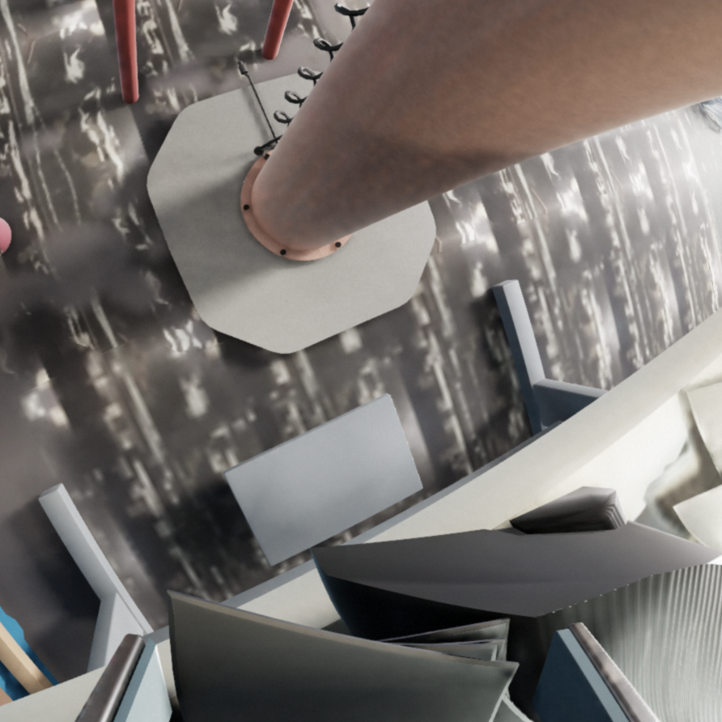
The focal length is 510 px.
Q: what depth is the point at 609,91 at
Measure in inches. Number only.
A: 8.2
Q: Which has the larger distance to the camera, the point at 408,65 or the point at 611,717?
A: point at 408,65
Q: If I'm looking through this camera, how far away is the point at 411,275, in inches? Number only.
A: 36.9
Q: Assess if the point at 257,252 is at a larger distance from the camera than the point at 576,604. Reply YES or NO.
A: YES
